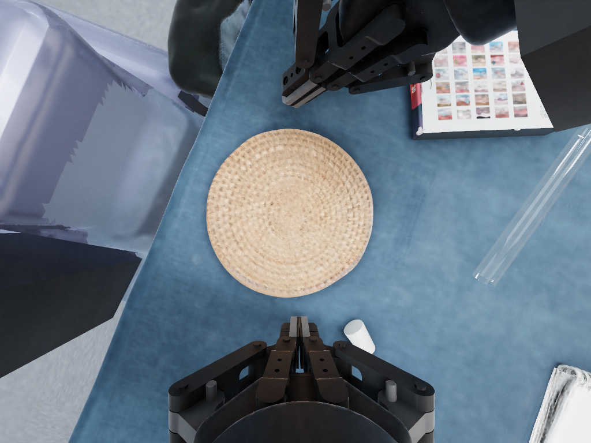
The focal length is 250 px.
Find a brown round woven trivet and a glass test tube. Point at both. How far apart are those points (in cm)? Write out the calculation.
Brown round woven trivet: pixel (300, 207), depth ~ 23.2 cm
Glass test tube: pixel (530, 214), depth ~ 23.7 cm
Gap across the image ~ 22.0 cm
Depth gap = 23.7 - 23.2 = 0.5 cm
Total distance = sqrt(gap across the image**2 + depth gap**2) = sqrt(22.0**2 + 0.5**2) = 22.0 cm
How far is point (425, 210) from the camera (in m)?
0.248
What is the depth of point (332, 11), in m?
0.151
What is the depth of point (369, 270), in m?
0.242
